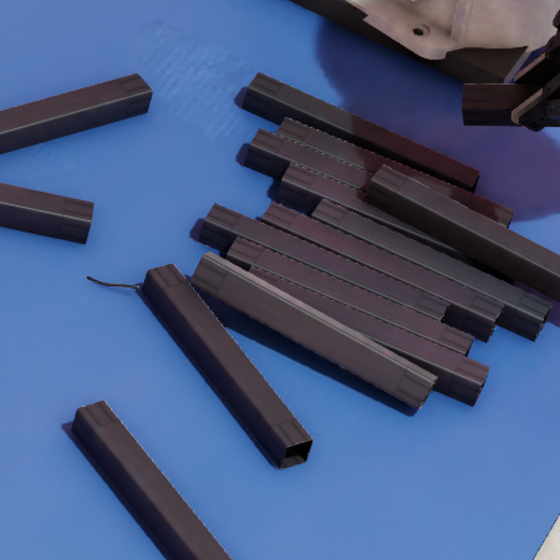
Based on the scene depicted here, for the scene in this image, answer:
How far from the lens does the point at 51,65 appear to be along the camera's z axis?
8.960ft

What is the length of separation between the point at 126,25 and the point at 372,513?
470 millimetres

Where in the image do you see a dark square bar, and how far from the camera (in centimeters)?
(230, 225), 261.8 centimeters

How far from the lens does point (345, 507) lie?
248.0 cm

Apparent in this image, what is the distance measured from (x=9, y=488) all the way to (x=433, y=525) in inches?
10.54

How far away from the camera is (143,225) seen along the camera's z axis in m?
2.631

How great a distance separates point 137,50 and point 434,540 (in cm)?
47.2

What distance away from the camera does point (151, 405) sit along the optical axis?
8.227 feet

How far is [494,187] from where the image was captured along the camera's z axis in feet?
9.002

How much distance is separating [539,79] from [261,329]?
0.824 ft

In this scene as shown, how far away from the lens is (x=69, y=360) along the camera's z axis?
2520mm

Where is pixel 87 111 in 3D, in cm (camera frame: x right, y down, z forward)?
(-12.9, -11.3, 267.3)

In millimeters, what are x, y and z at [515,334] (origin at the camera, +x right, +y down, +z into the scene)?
(155, 36, 2636)

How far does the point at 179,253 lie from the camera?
103.11 inches

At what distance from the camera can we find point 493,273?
8.701ft
